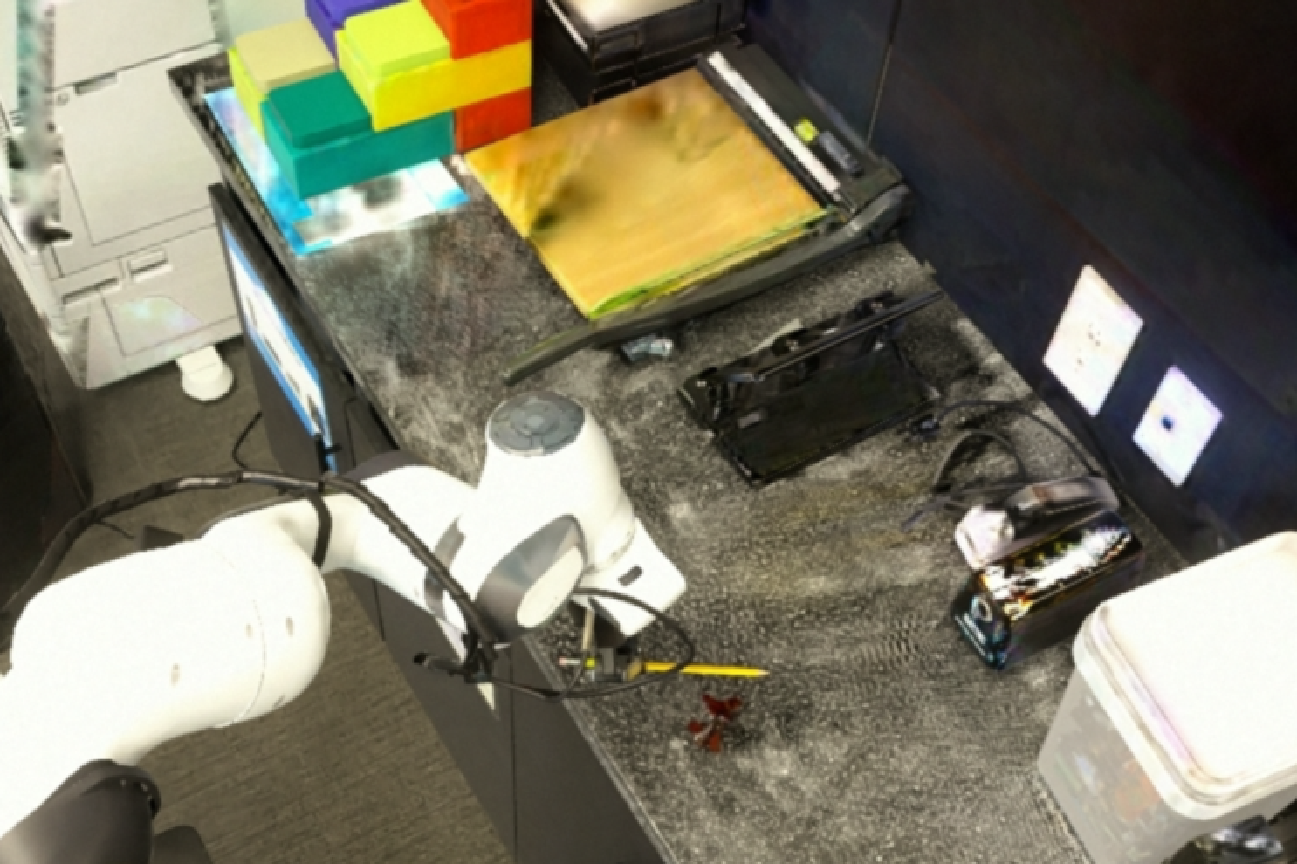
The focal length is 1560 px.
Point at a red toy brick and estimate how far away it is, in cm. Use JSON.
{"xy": [498, 121], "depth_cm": 183.7}
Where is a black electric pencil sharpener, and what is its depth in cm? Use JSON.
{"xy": [1023, 608], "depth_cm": 145.1}
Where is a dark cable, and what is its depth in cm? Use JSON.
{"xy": [917, 515], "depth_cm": 152.0}
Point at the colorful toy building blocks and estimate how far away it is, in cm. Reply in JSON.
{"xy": [311, 112], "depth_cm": 173.3}
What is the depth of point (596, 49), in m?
1.796
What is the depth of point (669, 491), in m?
1.609
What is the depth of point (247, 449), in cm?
263.3
